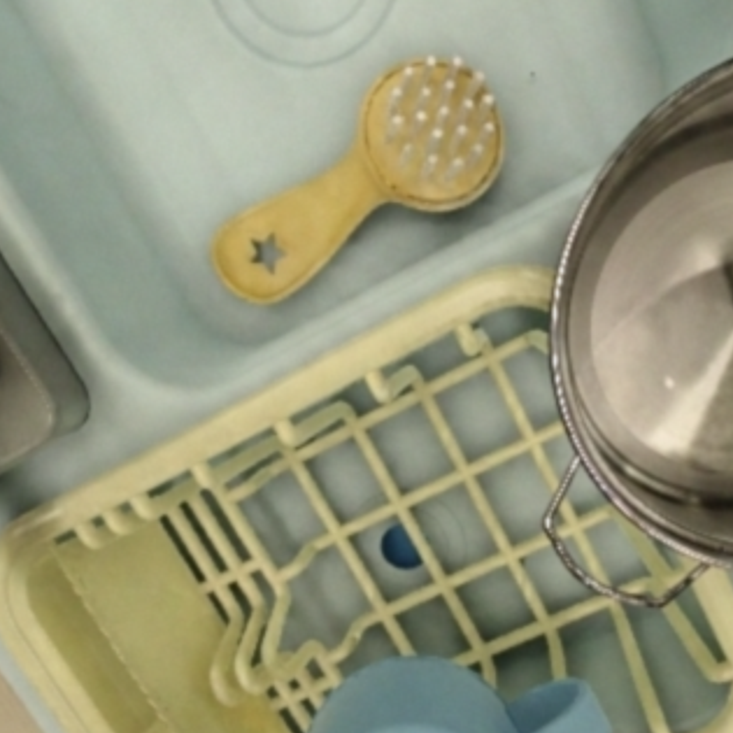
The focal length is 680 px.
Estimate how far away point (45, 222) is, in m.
0.172
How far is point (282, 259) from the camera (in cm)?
21.5
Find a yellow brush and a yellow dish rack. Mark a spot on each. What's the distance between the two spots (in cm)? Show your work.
Yellow brush: pixel (422, 159), depth ≈ 19.3 cm
Yellow dish rack: pixel (89, 657), depth ≈ 19.8 cm
Offset across the image ≈ 17.2 cm
Depth offset = 19.8 - 19.3 = 0.5 cm
Straight-line distance = sqrt(offset across the image^2 + depth offset^2) = sqrt(17.2^2 + 0.5^2) = 17.2 cm
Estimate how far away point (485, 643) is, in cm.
25.7
